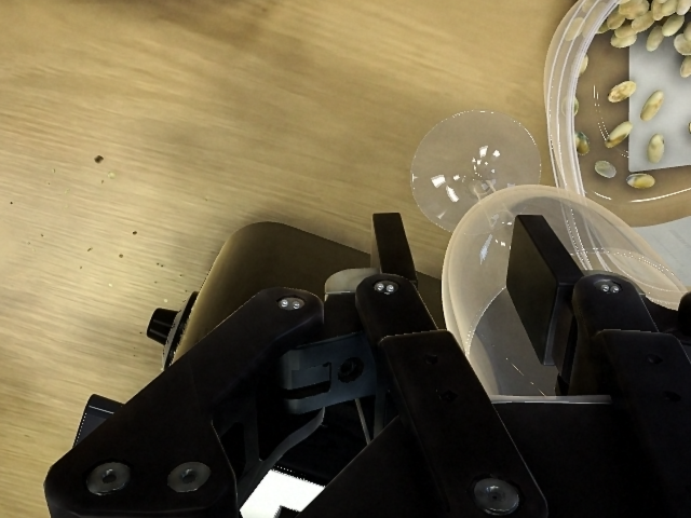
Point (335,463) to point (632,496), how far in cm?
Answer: Roughly 19.7 cm
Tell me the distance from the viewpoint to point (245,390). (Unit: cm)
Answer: Roughly 10.5 cm
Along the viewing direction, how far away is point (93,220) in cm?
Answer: Roughly 42.6 cm
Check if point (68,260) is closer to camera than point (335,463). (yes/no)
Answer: No
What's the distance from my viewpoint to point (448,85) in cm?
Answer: Roughly 39.1 cm
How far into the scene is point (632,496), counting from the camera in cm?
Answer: Roughly 8.4 cm
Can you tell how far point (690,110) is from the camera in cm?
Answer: Roughly 39.3 cm
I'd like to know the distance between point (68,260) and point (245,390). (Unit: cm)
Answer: Roughly 37.2 cm
